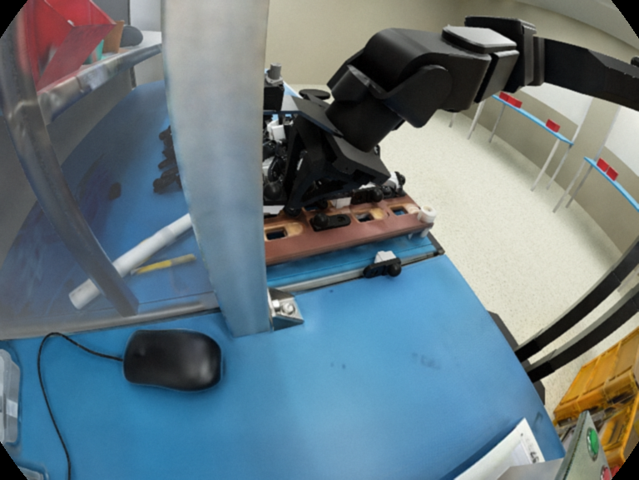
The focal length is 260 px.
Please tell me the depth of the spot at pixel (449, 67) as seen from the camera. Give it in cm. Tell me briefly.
The spot at pixel (449, 67) sits about 15.4 centimetres away.

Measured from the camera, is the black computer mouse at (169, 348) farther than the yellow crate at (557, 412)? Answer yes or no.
No.

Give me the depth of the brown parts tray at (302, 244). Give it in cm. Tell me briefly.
Roughly 30.1 centimetres from the viewpoint.

